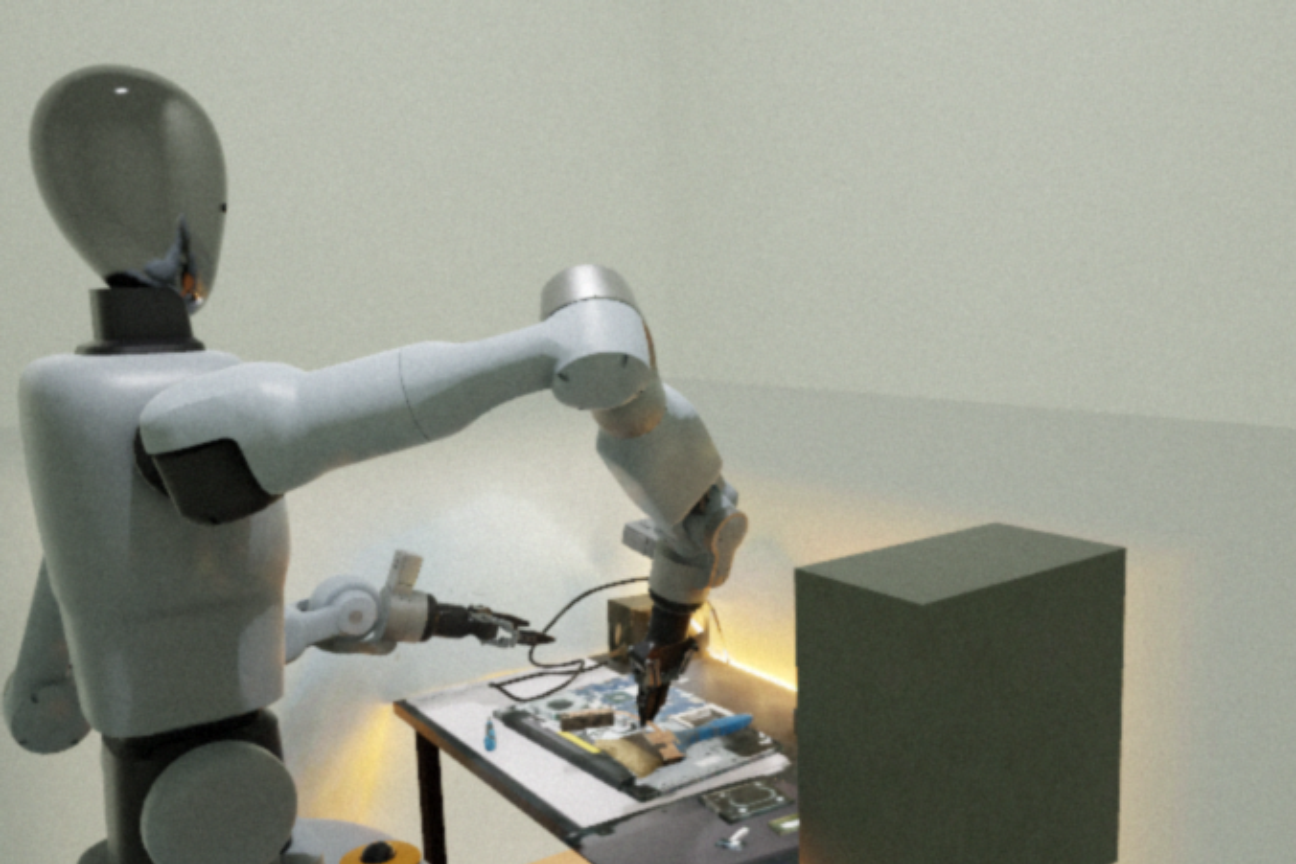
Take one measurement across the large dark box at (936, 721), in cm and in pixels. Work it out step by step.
Real size: about 33.5 cm
Edges: (797, 721), (1121, 721)
Size in pixels = 1121 - 797 = 324 px
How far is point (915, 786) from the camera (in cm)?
99.0
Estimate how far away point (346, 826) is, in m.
1.474
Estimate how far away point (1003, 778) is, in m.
1.055
